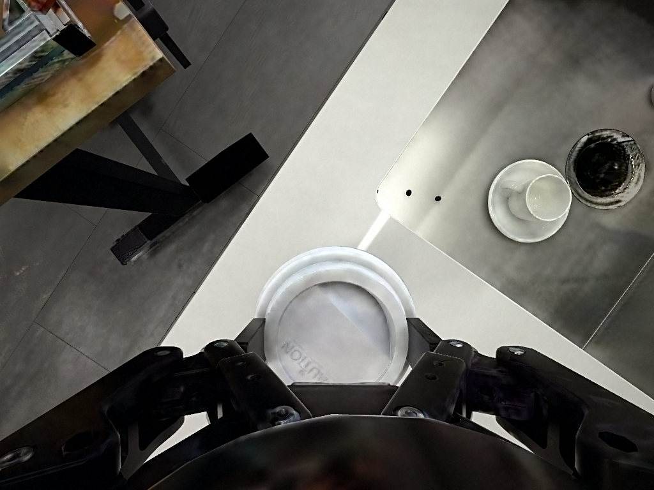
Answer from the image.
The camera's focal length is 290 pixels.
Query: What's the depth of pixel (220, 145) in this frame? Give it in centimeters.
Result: Pixel (220, 145) sits about 112.4 cm away.
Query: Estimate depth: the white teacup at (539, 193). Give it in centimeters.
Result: I'd say 42.6 cm.
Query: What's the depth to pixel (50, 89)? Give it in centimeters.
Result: Maybe 40.0 cm.
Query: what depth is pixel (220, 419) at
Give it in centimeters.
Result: I'd estimate 6.8 cm.
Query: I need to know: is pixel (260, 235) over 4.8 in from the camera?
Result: yep
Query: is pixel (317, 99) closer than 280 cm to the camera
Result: yep
